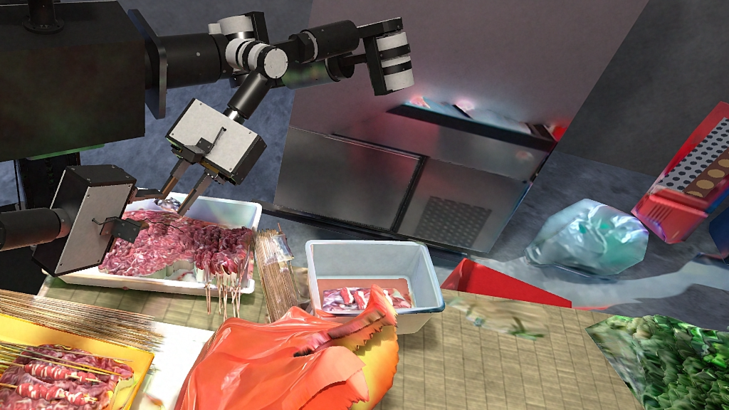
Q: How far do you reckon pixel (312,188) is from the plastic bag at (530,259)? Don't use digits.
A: One hundred six centimetres.
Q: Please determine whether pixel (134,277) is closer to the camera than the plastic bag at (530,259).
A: Yes.
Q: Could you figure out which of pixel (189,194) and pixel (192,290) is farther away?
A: Pixel (192,290).
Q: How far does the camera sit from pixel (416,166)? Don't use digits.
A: Two hundred eight centimetres.
